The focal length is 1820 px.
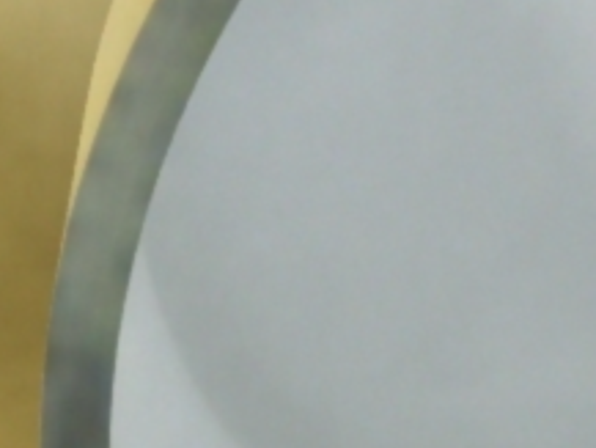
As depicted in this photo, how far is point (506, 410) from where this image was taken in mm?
163

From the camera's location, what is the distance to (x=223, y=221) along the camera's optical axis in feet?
0.521

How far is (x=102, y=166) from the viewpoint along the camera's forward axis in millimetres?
69

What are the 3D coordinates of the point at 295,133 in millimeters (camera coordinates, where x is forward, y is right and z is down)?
(157, 0, -8)

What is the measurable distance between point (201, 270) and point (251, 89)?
0.054 feet

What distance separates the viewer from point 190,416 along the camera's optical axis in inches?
5.69

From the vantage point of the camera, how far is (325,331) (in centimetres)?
16.1

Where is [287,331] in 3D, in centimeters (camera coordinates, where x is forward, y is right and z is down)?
(16.1, -0.1, 0.9)

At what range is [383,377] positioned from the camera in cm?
16.2

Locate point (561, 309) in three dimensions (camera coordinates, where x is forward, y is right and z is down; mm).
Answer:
(161, 23, 8)

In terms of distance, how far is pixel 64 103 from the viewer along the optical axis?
0.531ft

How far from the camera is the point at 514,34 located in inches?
6.15

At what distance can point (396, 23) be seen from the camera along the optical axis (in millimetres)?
156
